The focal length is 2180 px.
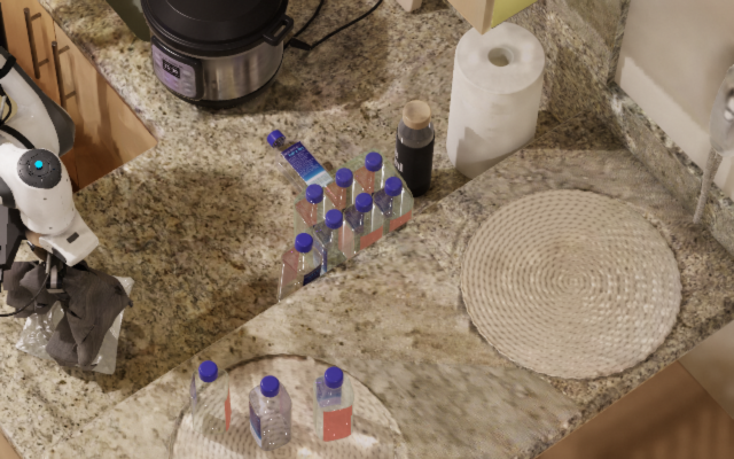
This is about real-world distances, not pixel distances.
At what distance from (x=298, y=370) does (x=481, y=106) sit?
57.4 cm

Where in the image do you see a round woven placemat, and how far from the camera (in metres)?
[570,253], 3.800 metres

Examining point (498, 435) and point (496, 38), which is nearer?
point (498, 435)

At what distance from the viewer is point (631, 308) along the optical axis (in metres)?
3.743

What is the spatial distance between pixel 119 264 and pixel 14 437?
38.2 centimetres

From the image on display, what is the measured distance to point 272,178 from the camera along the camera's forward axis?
4.014 metres

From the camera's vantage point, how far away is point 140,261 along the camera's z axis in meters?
3.911

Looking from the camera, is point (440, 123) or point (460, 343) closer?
point (460, 343)

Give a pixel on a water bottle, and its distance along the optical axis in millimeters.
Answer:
(264, 409), 3466 millimeters

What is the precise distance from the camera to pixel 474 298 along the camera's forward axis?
3744mm

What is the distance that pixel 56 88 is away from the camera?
15.148 ft

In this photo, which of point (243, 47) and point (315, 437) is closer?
point (315, 437)

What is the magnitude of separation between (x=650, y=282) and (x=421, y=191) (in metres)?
0.472

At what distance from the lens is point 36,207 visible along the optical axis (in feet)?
11.212

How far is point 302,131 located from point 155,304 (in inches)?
17.93

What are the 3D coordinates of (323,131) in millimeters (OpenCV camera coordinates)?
(-80, -183, 4073)

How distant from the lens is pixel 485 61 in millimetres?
3818

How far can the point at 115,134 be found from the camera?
4.432 metres

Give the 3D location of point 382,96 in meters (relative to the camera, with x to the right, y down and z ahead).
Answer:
(0.029, -0.250, 4.119)
